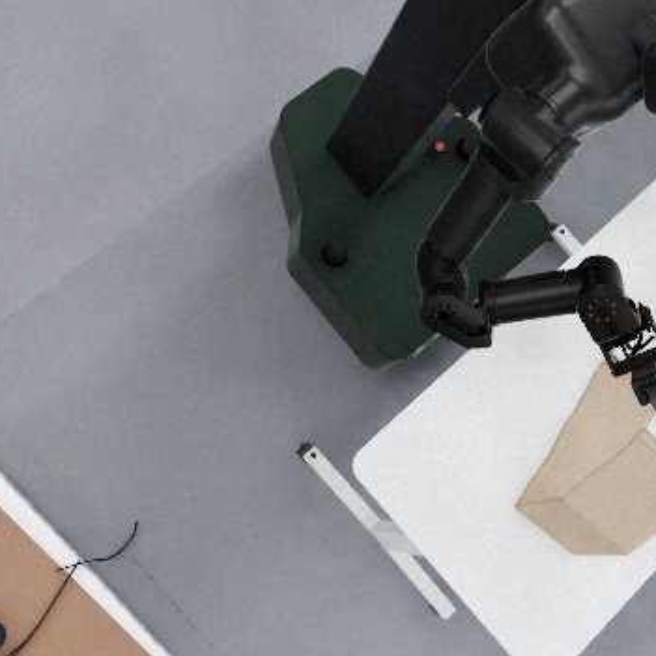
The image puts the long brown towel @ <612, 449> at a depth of 1.86 metres.
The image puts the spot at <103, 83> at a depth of 2.57 metres.
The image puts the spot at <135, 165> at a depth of 2.55 metres.
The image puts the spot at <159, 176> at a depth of 2.56 metres.
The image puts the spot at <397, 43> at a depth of 1.78 metres.
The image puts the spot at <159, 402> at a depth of 2.46 metres.
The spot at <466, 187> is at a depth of 1.40 metres.
